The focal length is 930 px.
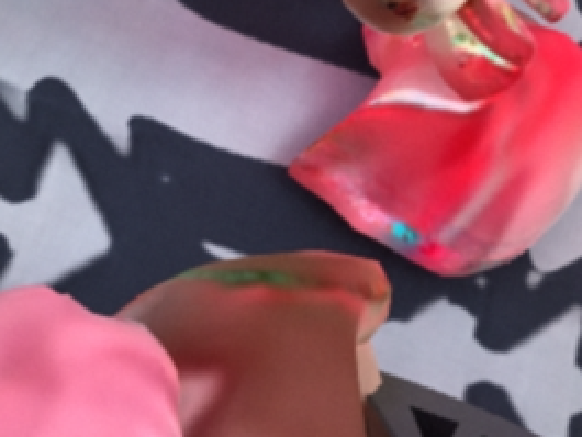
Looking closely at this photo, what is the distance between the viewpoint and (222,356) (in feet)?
0.293

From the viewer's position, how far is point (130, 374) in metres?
0.084

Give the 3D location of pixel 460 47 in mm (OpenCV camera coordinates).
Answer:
(33, -33, 178)

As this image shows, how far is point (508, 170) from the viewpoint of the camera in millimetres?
188

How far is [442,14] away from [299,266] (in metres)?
0.085

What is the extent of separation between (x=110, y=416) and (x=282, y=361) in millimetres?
17

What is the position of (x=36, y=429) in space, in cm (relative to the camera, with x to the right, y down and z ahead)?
(-2.1, 1.7, 7.7)

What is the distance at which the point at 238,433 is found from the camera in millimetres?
87

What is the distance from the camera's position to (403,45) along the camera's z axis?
0.200 meters

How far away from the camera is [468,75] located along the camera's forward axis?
0.181m

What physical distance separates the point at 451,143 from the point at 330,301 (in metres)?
0.099

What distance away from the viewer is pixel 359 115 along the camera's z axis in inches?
7.52

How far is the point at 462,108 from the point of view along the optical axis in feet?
0.613

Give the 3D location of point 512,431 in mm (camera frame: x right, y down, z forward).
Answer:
(23, 22, 97)

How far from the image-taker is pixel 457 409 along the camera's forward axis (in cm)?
10.4
